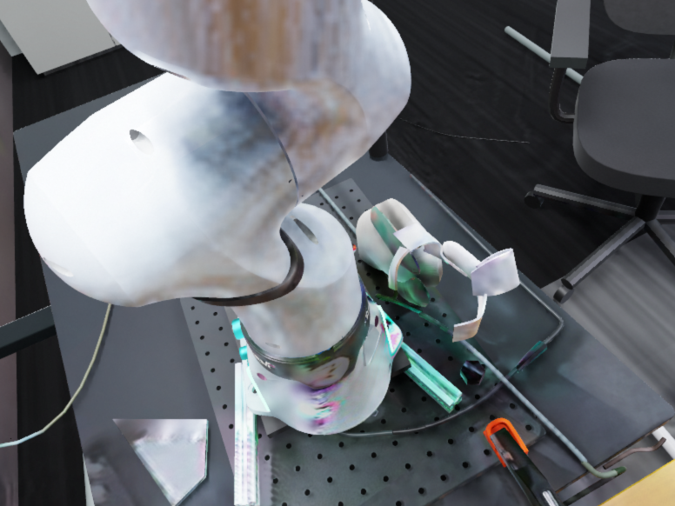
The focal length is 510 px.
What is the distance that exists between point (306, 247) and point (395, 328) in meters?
0.25

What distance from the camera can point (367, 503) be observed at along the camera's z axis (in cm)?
51.4

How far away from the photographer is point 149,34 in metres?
0.17

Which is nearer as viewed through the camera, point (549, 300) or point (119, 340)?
point (549, 300)

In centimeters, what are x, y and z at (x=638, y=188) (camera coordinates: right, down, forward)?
(65.8, -14.3, 110.8)

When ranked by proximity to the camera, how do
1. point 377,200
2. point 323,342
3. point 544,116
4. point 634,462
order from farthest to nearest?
point 544,116, point 634,462, point 377,200, point 323,342

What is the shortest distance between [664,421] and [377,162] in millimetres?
510

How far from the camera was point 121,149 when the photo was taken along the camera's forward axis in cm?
24.2

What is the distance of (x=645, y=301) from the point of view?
142.4 cm

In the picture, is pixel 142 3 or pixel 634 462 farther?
pixel 634 462

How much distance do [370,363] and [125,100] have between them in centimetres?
33.8

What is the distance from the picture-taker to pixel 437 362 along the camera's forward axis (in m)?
0.59

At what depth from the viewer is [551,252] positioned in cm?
156.7

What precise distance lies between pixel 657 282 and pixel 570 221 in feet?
0.99

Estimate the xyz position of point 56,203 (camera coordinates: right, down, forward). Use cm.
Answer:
(-13.2, -2.4, 23.6)

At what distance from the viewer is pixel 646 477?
1.659 feet

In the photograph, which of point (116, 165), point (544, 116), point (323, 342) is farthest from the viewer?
point (544, 116)

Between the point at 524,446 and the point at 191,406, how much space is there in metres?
0.37

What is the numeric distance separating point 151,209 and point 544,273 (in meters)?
1.47

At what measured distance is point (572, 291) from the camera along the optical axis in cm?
144.2

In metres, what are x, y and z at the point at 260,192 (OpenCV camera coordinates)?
(-0.042, -0.033, 0.274)

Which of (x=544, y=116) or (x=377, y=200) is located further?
(x=544, y=116)

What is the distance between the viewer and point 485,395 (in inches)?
21.40
